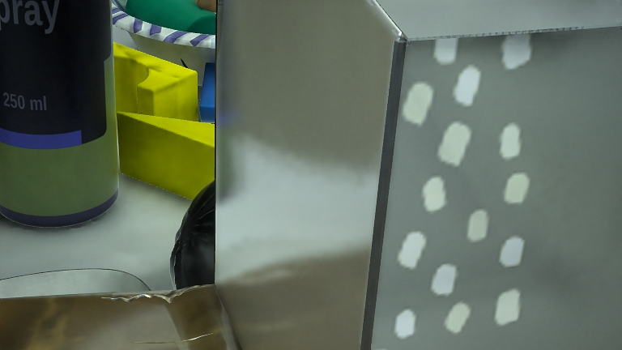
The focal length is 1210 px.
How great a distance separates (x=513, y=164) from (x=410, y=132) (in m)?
0.02

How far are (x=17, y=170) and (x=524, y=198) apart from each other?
29.1 cm

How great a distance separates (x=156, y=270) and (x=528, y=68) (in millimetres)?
277

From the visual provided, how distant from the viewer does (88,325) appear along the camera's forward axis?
326 mm

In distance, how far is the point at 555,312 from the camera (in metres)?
0.23

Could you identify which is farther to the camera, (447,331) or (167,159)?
(167,159)

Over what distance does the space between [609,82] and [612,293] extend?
0.158ft

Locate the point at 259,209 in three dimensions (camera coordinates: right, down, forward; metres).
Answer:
(-0.012, 0.008, 0.278)

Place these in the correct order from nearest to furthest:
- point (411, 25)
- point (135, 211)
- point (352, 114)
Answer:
point (411, 25)
point (352, 114)
point (135, 211)

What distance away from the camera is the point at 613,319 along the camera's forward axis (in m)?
0.24

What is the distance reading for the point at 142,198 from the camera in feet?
1.64

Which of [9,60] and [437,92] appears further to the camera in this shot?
[9,60]

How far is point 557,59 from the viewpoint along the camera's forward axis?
0.648 feet

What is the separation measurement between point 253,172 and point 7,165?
0.21 m

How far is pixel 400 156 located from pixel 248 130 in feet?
0.28

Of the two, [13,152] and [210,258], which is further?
[13,152]

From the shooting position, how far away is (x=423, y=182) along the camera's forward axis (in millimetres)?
203

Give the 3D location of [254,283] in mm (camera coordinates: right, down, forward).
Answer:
(-14, 26, 292)

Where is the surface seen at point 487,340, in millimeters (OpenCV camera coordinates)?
(33, 31, 228)

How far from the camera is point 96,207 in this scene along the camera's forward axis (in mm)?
477

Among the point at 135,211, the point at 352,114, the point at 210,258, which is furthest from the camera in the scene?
the point at 135,211

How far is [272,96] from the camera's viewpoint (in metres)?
0.26

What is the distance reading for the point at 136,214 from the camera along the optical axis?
1.600 feet
